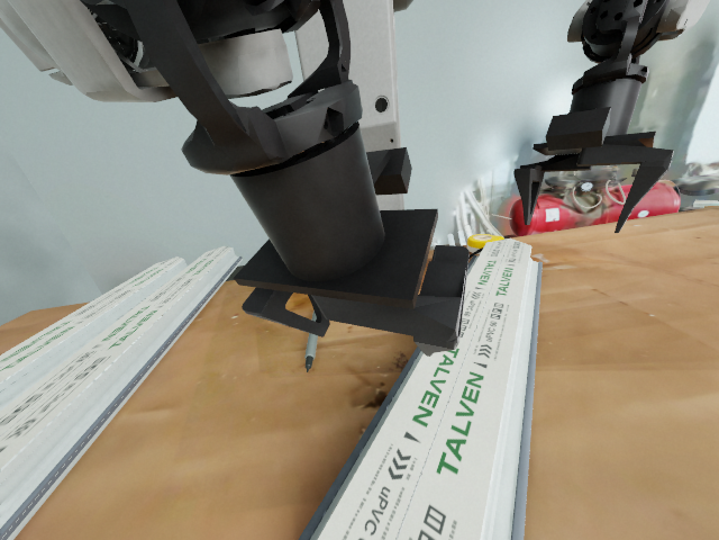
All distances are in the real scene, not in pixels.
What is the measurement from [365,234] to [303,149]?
0.148 ft

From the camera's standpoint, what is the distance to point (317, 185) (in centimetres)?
8.8

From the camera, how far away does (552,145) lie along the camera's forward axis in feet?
0.840

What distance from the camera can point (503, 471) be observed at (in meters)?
0.183

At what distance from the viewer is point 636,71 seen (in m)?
0.251

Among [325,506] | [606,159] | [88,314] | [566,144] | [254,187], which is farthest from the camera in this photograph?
[88,314]

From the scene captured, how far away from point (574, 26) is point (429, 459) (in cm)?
46.6

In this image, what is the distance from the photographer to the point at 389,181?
184 mm

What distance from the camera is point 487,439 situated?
179mm

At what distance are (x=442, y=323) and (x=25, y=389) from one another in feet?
1.771

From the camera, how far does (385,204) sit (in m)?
0.633

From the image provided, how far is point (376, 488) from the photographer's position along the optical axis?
0.161 metres

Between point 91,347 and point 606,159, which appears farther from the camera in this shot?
point 91,347

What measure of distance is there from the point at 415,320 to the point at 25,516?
0.354m

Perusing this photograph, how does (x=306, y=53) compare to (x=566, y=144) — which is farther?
(x=306, y=53)

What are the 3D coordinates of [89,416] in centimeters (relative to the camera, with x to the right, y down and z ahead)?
(-29.8, 16.2, 27.4)

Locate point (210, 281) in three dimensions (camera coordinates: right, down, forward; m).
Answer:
(-0.346, 0.027, 0.579)
